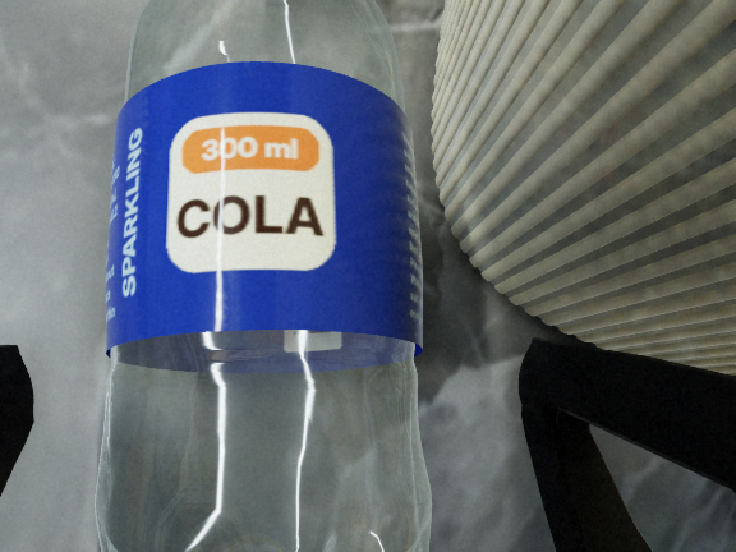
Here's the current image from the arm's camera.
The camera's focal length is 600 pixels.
Distance from the fingertips to the surface at x=109, y=139: 8 cm.
